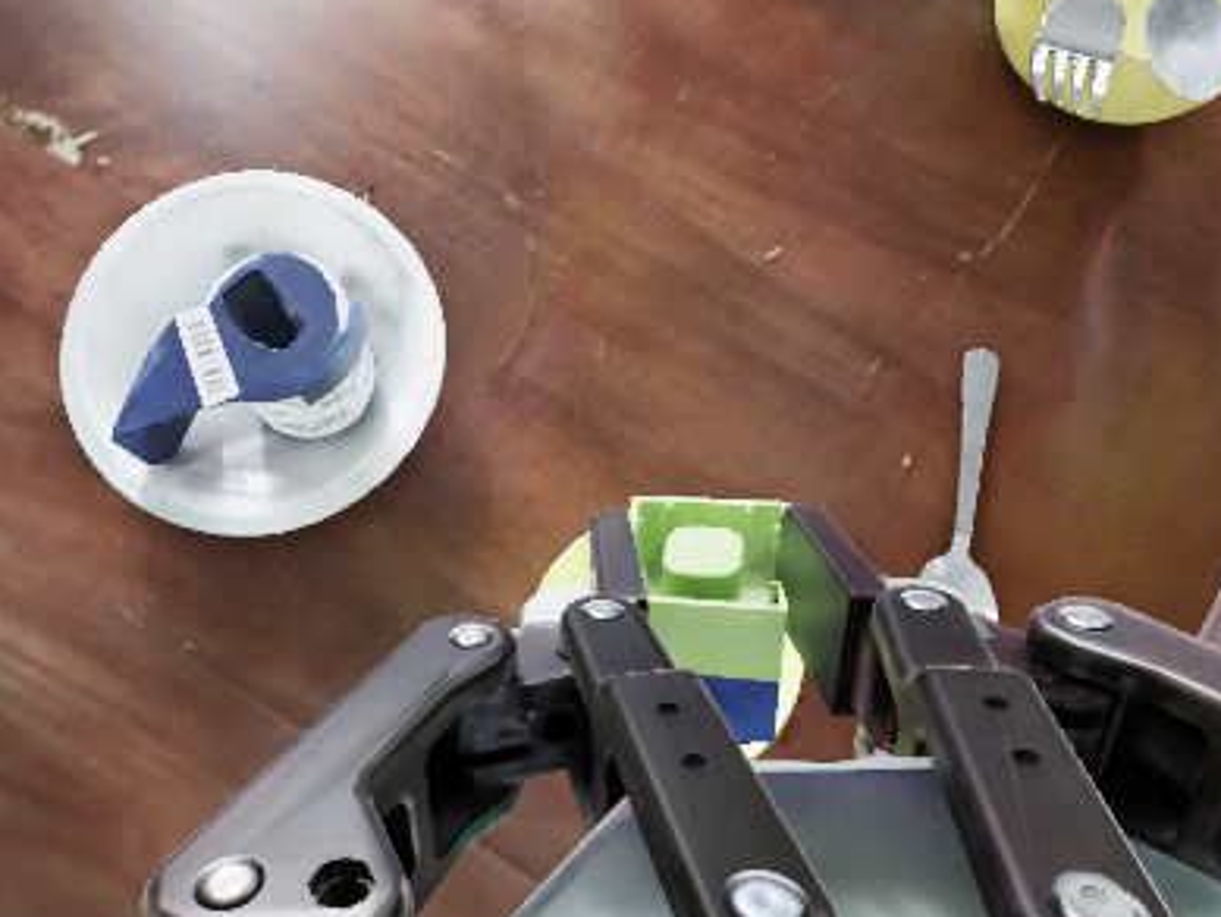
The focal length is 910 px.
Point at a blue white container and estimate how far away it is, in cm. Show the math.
Pixel: (271, 299)
Endpoints: (141, 368), (367, 335)
Span in pixels = √((367 − 141)² + (368 − 335)²) = 228 px
Physical span ≈ 7.5 cm
Depth = focal length × physical span ÷ span in pixels = 910 × 7.5 ÷ 228 = 29.9 cm
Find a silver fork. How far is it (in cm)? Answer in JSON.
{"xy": [1103, 23], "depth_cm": 32.3}
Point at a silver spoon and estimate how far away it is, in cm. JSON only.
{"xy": [1178, 29], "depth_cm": 32.7}
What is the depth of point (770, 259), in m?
0.364
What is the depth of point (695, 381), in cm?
35.5
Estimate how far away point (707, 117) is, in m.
0.377
